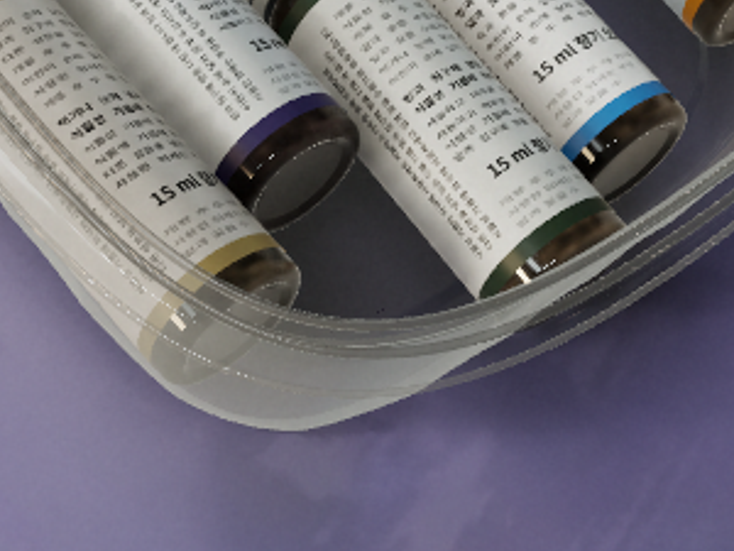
**Let me know whether the spot at pixel (360, 481) is farther from the camera than 10 inches. (yes/no)**
no

**Could you estimate how far the spot at pixel (314, 488) is from the camera? No need to be exact. Tell me briefly.**
It's about 8 inches away.

**Give me the direct distance from the spot at pixel (314, 488) to the spot at pixel (632, 535). No need to be exact. Tell me briefly.**
I'd say 2 inches.

**Give the depth of the spot at pixel (108, 390) relative to the camera. No need to be exact. Tell me briefly.**
8 inches, roughly.

**What distance separates the spot at pixel (106, 77) from the camera? No need to be exact. Tell me briefly.**
That's 8 inches.

